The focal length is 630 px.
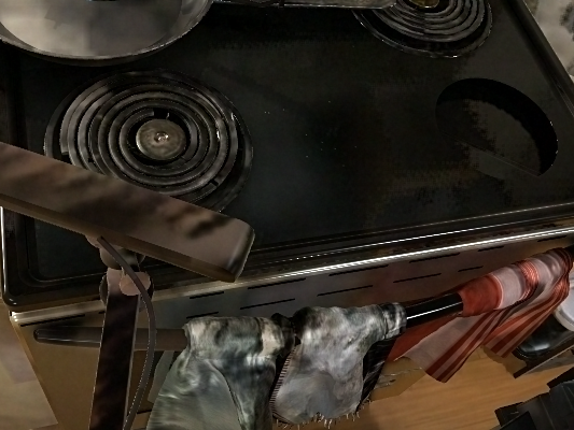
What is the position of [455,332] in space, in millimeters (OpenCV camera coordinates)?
(233, 163, 880)

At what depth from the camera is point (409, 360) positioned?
1.229 metres

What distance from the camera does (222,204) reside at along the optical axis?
2.252 feet

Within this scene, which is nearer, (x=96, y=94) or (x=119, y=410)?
(x=119, y=410)

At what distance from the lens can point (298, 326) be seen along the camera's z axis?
692mm

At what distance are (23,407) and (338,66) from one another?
32.35 inches

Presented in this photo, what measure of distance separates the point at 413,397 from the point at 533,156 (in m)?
0.917

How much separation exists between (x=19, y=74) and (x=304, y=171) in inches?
13.64

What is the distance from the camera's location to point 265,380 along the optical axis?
0.693 meters

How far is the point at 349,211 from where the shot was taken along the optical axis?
0.720 metres

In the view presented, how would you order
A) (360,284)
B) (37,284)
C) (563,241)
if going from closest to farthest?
(37,284)
(360,284)
(563,241)

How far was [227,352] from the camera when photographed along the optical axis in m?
0.671

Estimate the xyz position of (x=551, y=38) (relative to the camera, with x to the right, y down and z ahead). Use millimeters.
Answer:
(424, -283, 1019)

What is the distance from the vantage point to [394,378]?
1.347 metres

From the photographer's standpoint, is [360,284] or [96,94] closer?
[96,94]

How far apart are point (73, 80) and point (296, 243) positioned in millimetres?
326

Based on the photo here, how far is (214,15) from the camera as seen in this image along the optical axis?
0.835 m

